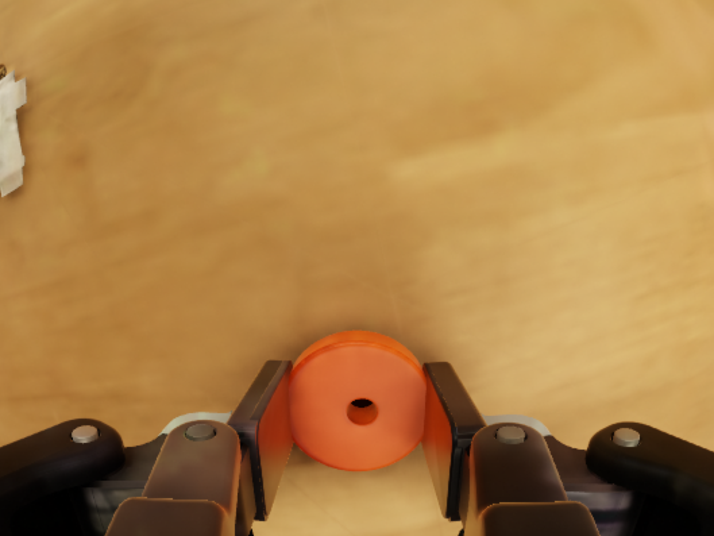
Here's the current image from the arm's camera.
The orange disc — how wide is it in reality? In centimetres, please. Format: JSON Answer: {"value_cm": 3}
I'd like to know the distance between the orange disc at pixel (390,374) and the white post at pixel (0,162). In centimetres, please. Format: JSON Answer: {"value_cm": 14}
